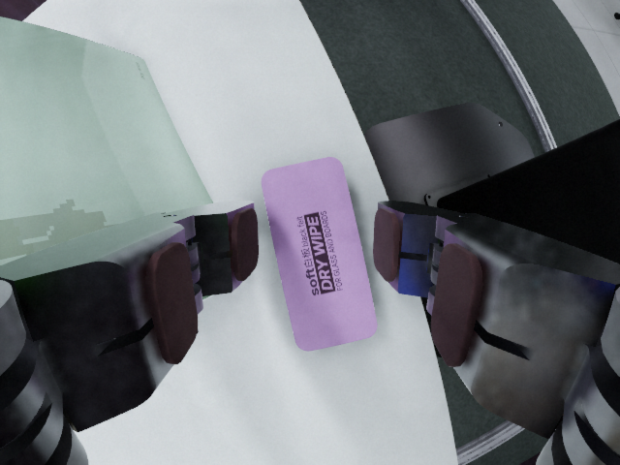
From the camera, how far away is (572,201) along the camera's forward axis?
0.703 feet

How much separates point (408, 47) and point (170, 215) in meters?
1.07

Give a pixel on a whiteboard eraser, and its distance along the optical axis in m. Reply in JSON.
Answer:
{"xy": [327, 311], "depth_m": 0.161}

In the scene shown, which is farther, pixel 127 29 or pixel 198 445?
pixel 127 29

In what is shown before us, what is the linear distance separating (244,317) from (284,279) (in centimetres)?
5.3

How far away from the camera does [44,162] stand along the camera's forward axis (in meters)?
0.09

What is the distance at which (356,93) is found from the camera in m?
0.85

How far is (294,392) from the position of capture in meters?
0.19

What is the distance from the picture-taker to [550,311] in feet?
0.13

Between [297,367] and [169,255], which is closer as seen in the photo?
[169,255]

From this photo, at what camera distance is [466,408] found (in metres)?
0.79

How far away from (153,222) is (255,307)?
12.2cm

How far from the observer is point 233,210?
0.385ft

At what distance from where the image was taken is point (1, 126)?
75mm

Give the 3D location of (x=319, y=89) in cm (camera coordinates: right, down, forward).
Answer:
(0.7, -10.6, 20.2)

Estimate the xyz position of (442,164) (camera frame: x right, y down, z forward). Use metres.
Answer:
(0.279, -0.144, 0.572)

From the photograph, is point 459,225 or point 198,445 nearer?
point 459,225

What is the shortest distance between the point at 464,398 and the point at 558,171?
88.0 centimetres
